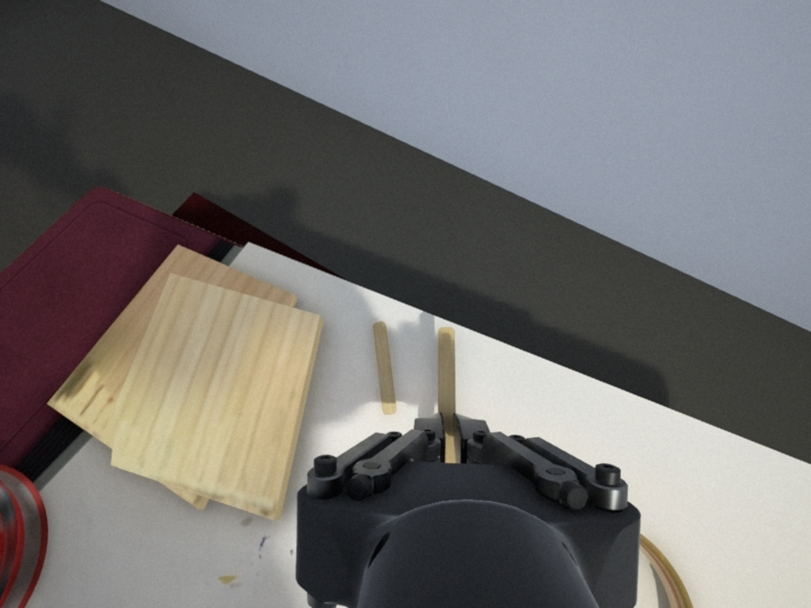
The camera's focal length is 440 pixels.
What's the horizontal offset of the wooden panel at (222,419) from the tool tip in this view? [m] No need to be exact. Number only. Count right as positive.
-0.13
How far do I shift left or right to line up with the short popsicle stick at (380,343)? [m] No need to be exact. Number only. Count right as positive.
-0.04
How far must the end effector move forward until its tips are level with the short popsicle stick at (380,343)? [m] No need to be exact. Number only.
0.04
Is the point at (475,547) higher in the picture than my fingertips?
no
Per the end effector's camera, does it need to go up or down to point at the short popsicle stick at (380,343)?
up
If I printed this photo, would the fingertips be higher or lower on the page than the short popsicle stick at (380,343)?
lower
